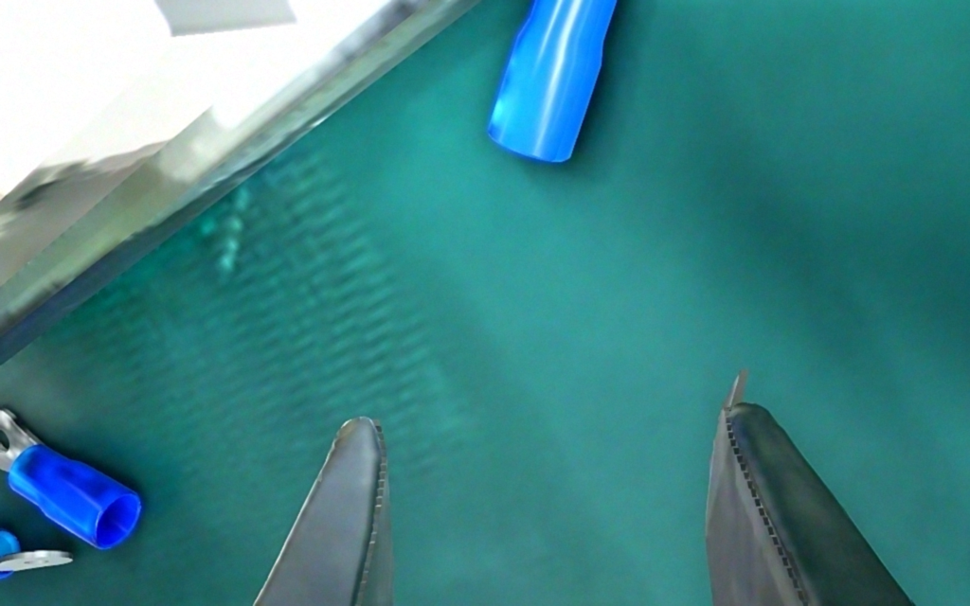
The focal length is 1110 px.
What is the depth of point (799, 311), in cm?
15.4
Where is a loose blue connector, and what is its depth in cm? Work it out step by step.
Pixel: (528, 106)
Endpoints: (510, 57), (594, 85)
Size in the image = sqrt((594 - 510)**2 + (85 - 57)**2) = 89 px
True size ~ 1.2 cm
Distance = focal length * true size / size in the image = 1110 * 1.2 / 89 = 15.0 cm
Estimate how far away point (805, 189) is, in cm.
15.0
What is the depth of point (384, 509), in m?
0.100
